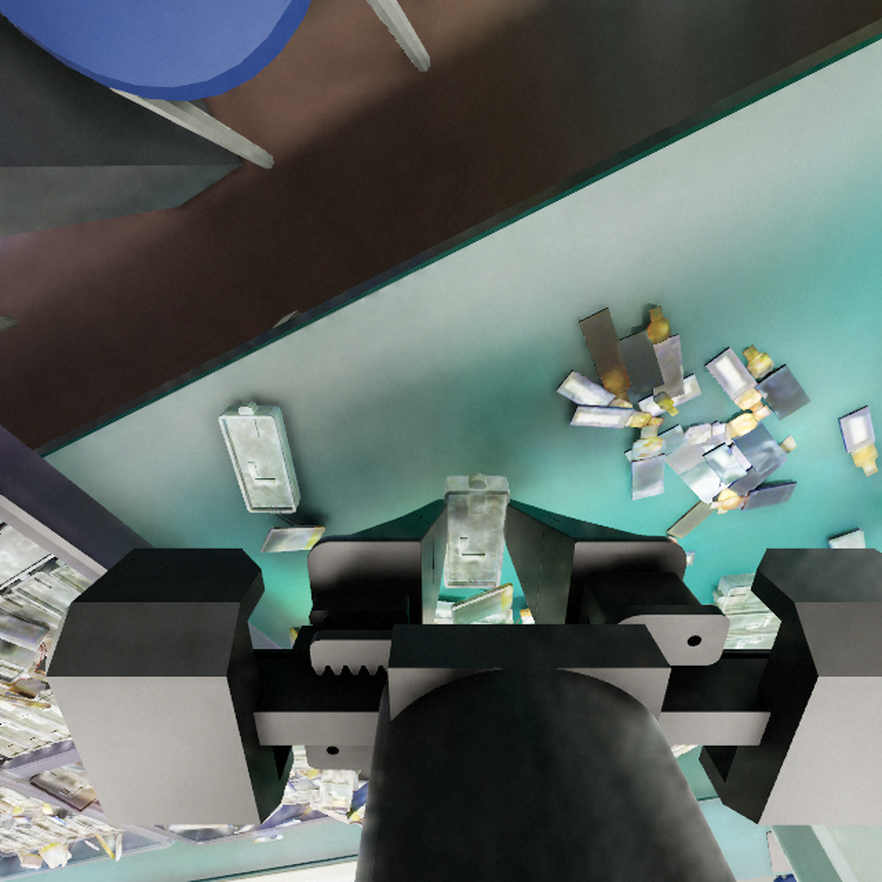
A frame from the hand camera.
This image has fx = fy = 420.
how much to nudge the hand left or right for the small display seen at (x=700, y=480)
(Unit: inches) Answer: right 4.8 in
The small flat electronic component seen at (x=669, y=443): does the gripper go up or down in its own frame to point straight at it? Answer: up
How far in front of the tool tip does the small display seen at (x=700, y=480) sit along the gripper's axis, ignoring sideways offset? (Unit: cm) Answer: about 4.4 cm
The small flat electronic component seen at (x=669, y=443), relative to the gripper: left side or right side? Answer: right
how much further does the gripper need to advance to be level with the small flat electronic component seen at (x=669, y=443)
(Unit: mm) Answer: about 38 mm
